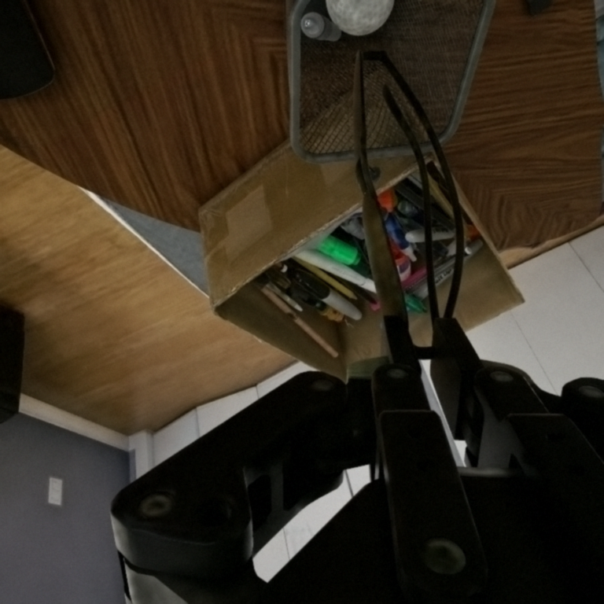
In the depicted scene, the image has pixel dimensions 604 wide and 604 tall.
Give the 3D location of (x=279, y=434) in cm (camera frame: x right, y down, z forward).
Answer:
(-0.5, 2.7, 10.4)

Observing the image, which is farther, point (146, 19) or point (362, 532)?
point (146, 19)

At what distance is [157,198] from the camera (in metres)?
0.440

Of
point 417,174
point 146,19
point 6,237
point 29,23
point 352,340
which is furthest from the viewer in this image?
point 6,237

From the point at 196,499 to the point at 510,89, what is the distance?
44.3cm

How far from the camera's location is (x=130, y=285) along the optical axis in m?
1.941

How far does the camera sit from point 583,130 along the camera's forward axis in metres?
0.479

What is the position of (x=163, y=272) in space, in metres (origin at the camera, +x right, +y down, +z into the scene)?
(-0.525, -0.111, 1.923)

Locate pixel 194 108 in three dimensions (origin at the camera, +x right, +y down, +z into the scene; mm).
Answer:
(-80, -145, 380)

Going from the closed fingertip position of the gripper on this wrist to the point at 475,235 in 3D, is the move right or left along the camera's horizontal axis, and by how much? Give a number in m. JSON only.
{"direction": "right", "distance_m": 0.139}

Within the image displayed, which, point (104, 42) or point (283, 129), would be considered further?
point (283, 129)

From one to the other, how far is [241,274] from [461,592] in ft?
1.083

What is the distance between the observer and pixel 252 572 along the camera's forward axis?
0.082 meters

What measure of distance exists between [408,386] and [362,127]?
114 mm

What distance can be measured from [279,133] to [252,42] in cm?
7.7

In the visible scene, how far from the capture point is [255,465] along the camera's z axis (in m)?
0.099

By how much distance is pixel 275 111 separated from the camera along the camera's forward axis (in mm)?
396

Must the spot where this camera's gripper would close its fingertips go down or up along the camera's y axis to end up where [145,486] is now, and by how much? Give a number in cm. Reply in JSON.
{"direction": "down", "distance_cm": 1.8}

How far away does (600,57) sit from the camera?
0.959m

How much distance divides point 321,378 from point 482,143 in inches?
16.28

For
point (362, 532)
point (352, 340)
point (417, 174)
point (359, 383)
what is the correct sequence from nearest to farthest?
point (362, 532)
point (359, 383)
point (417, 174)
point (352, 340)

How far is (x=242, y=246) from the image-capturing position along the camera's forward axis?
395 millimetres

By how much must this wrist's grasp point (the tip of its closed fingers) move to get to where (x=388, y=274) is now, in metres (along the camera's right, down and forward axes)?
(-0.010, -0.024, -0.002)

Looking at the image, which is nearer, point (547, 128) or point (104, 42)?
point (104, 42)

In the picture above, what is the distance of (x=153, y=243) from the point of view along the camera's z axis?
3.943 ft

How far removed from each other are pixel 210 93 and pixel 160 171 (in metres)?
0.080

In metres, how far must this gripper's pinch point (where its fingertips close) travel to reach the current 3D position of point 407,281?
0.371
